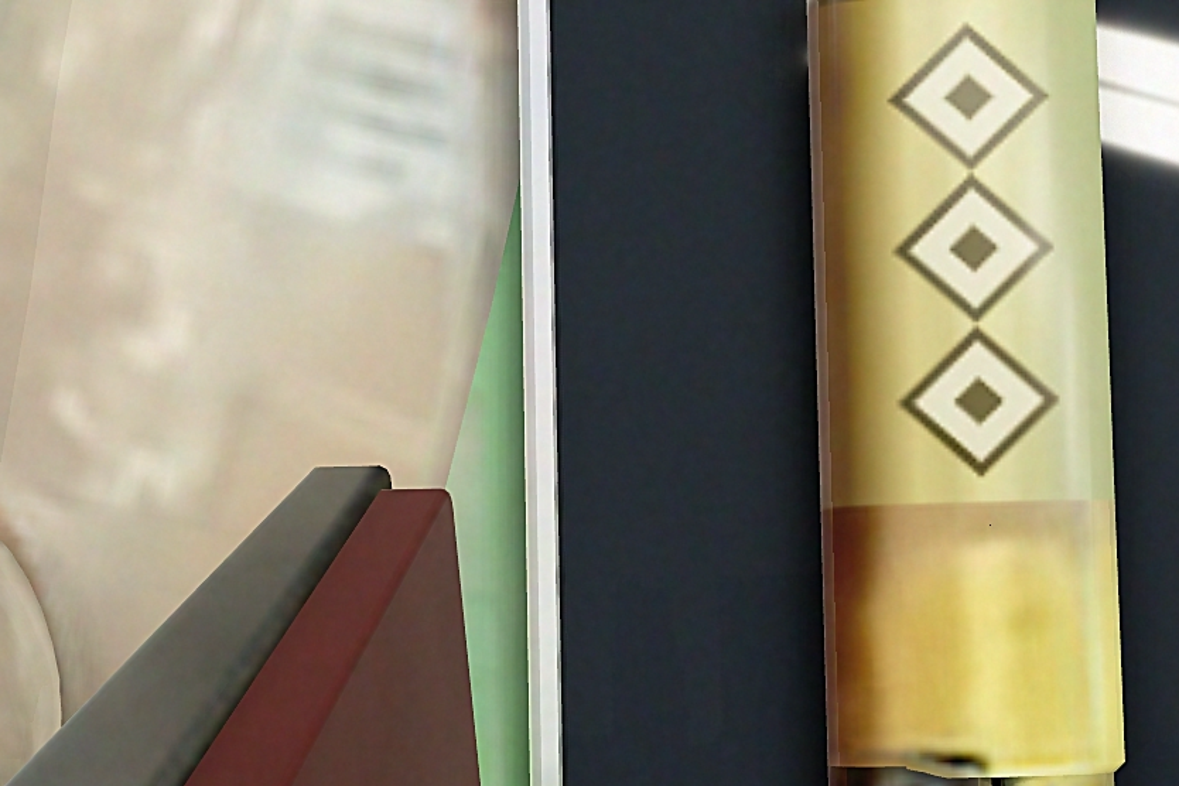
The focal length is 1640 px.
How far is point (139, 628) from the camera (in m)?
0.15
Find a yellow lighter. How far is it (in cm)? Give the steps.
Position in the image: (957, 248)
Edge pixels: (820, 473), (1113, 464)
Apparent size = sqrt((1113 - 820)^2 + (473 - 464)^2) = 293 px
Real size ≈ 2.4 cm
Distance = focal length * real size / apparent size = 1640 * 2.4 / 293 = 13.4 cm
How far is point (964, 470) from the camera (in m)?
0.13
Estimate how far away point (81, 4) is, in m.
0.16
